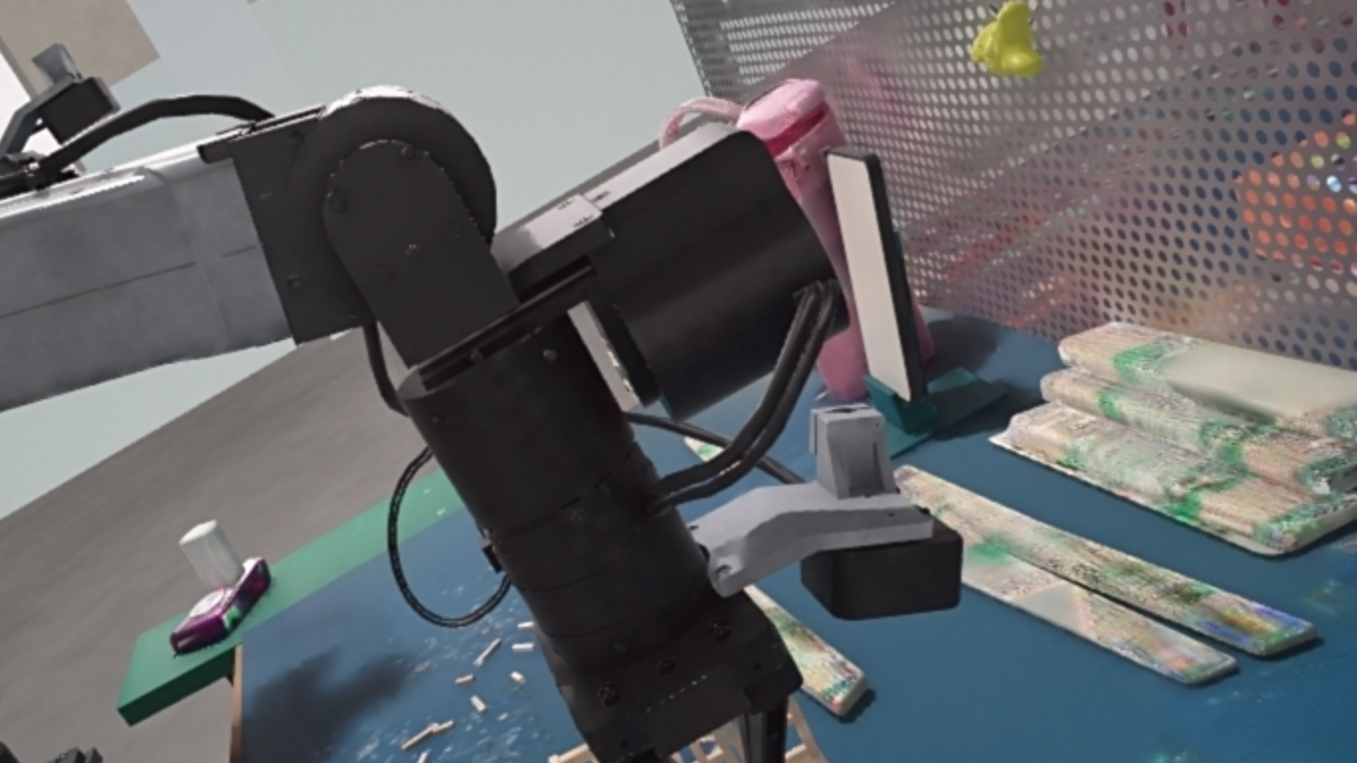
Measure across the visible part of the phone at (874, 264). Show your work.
True span ≈ 15.3 cm
Endpoints: (851, 148), (902, 400)
Span in the image = √((902 - 851)² + (400 - 148)²) = 257 px
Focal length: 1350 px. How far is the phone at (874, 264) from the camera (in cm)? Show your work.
Depth = focal length · true span / span in the image = 1350 · 15.3 / 257 = 80.4 cm
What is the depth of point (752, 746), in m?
0.457
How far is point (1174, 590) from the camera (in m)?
0.569
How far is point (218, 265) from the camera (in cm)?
35.7
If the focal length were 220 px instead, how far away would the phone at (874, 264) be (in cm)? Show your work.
Depth = focal length · true span / span in the image = 220 · 15.3 / 257 = 13.1 cm
